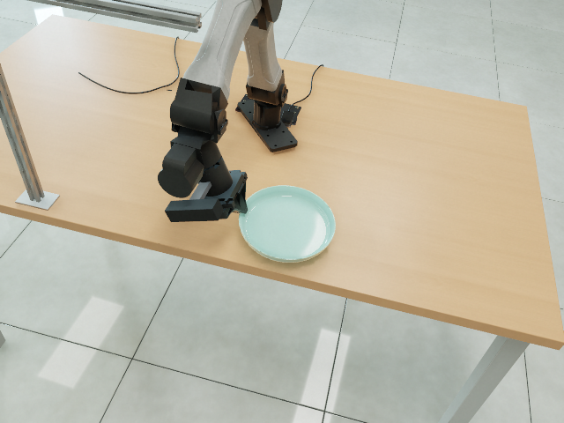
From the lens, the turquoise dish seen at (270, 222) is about 1.00 m away.
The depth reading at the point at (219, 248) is 0.97 m.
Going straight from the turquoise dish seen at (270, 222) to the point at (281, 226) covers 0.02 m.
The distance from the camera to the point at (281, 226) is 1.00 m.
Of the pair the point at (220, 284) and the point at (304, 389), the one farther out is the point at (220, 284).
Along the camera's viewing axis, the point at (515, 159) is 1.24 m out.
